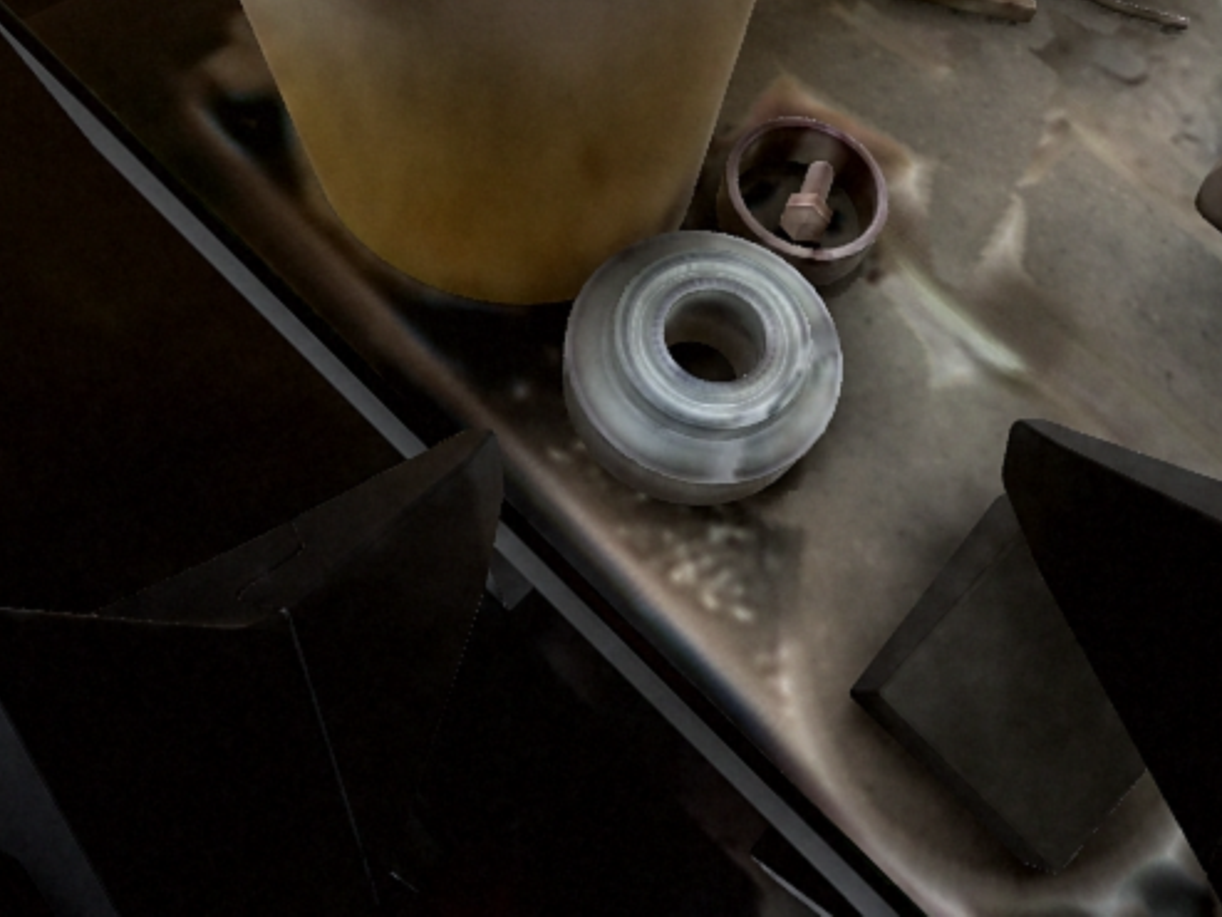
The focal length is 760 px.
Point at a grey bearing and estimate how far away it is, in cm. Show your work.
Location: (677, 283)
Opposite edges: (563, 368), (842, 368)
Span in the image = 842 - 563 = 279 px
Physical span ≈ 4.9 cm
Depth = focal length × physical span / span in the image = 760 × 4.9 / 279 = 13.3 cm
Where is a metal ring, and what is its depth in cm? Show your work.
Location: (801, 137)
Opposite edges: (731, 151), (876, 237)
Span in the image = √((876 - 731)² + (237 - 151)²) = 169 px
Physical span ≈ 3.5 cm
Depth = focal length × physical span / span in the image = 760 × 3.5 / 169 = 15.7 cm
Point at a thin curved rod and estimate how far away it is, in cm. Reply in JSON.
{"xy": [1099, 1], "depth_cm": 20.8}
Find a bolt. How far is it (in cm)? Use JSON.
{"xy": [799, 221], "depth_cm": 15.8}
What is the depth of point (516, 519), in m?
0.121
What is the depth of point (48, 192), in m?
0.280
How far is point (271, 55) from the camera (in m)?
0.108
